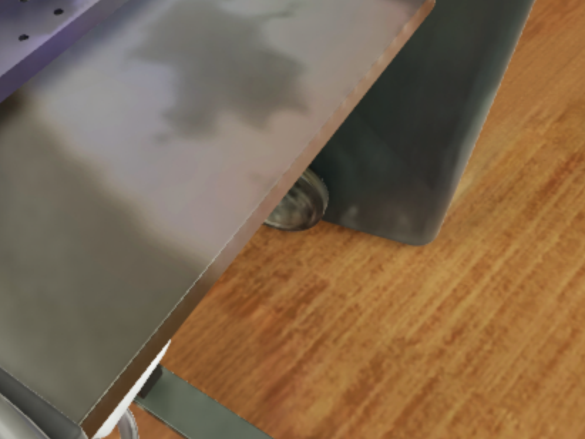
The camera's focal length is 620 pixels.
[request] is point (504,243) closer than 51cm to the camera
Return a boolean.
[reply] false
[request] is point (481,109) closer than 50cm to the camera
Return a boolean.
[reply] false
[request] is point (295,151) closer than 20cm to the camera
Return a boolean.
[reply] false
